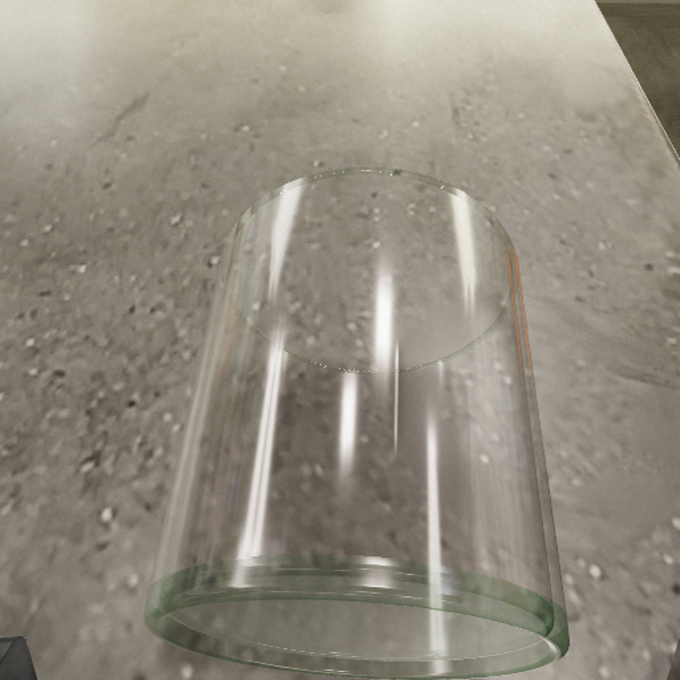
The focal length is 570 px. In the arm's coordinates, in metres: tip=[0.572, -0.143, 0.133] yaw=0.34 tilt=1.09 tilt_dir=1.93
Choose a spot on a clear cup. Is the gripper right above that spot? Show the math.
Clear cup: pixel (399, 393)
Spot straight below the gripper: (352, 671)
Gap right in the image ≈ 0.008 m
Gap up in the image ≈ 0.027 m
Image right, in the arm's axes = (cos(yaw), sin(yaw)) = (cos(0.34), sin(0.34)) = (0.943, 0.333)
Image up, in the arm's axes = (-sin(yaw), cos(yaw)) = (-0.333, 0.943)
Move = gap right * image right + gap up * image up = 0.008 * (0.943, 0.333) + 0.027 * (-0.333, 0.943) = (-0.001, 0.028) m
Goal = tip + move = (0.572, -0.143) + (-0.001, 0.028) = (0.571, -0.115) m
Distance to move = sqrt((-0.001)^2 + 0.028^2) = 0.028 m
Lined up (within 0.02 m)? 0.028 >= 0.02, so no
